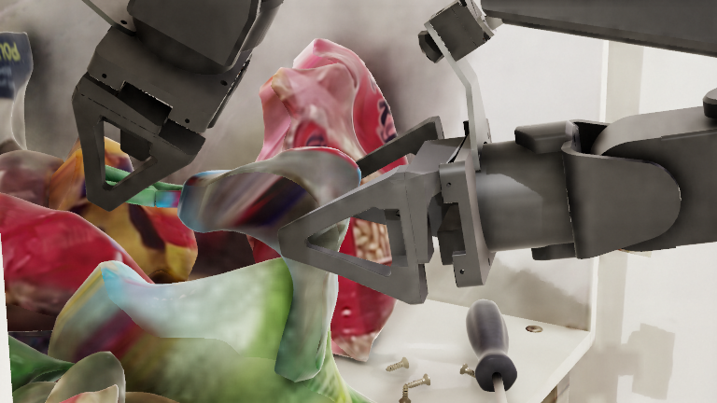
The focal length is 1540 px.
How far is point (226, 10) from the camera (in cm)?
72.3
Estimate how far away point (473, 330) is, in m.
1.014
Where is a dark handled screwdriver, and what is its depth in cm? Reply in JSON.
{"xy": [482, 341], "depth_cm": 99.3}
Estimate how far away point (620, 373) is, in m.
1.252
